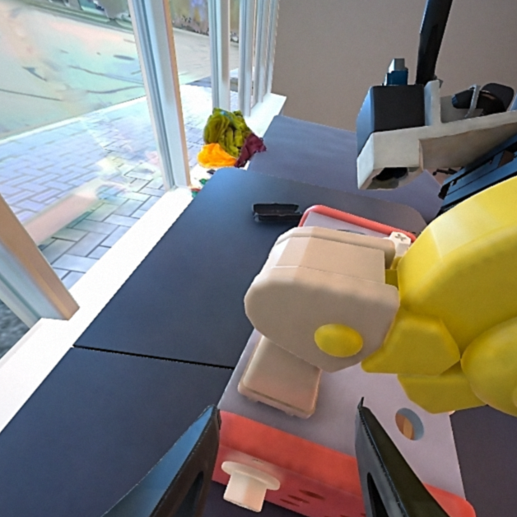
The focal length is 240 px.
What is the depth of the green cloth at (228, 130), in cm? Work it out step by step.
Physical span ≈ 28.5 cm
Edges: (221, 148), (237, 109)
Apparent span = √((237 - 221)² + (148 - 109)²) = 42 px
Distance = focal length × physical span / apparent span = 240 × 28.5 / 42 = 162.9 cm
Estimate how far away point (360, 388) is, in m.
0.137
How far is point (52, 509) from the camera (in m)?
0.187
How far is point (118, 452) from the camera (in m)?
0.217
